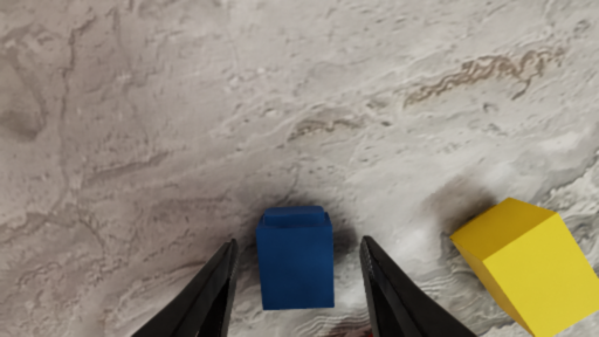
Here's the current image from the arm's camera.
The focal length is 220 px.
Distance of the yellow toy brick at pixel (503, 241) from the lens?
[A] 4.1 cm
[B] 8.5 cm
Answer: [B] 8.5 cm
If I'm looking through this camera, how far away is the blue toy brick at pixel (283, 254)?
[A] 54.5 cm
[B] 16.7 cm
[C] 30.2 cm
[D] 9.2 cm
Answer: [D] 9.2 cm
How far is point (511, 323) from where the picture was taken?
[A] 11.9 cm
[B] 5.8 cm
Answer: [A] 11.9 cm
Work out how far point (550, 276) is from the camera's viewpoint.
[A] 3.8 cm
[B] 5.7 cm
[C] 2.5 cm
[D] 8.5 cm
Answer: [D] 8.5 cm
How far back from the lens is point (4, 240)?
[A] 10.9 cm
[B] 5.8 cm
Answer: [A] 10.9 cm
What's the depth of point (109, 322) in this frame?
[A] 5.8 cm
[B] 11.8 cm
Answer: [B] 11.8 cm
